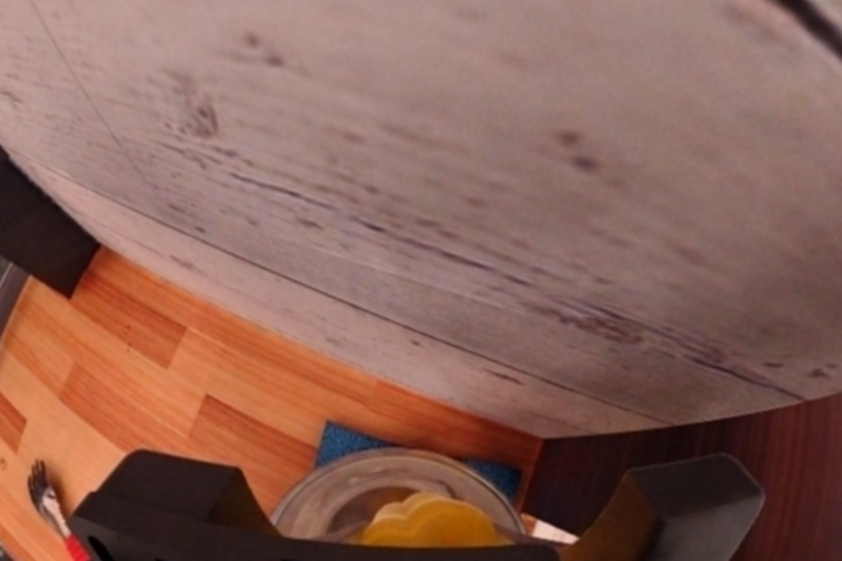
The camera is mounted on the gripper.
Q: Looking at the wrist camera feed, what's the up/down separation between the fork @ (48,499) and the gripper's pointing line? Give it in cm. Round it.
A: down: 4 cm
Q: How far from the camera would you say the fork @ (48,499) is? Give it in cm. Round it.
A: about 16 cm
Q: Left or right of the gripper: the fork @ (48,499)?
A: left
